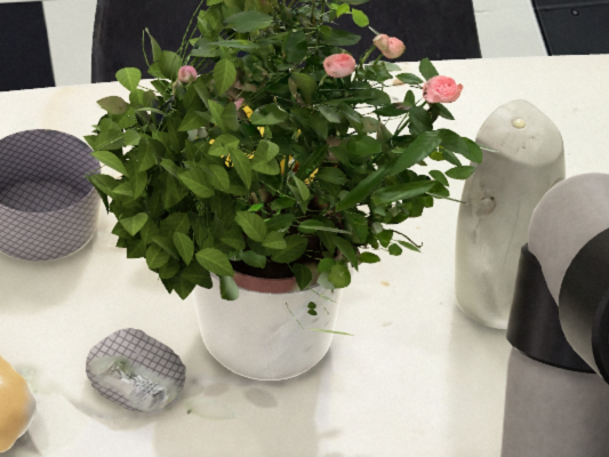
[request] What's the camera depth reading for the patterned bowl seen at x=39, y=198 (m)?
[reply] 2.38
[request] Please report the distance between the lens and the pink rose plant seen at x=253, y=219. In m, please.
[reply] 2.03
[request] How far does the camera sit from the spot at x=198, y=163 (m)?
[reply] 2.03
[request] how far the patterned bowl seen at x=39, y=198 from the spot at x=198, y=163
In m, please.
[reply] 0.38
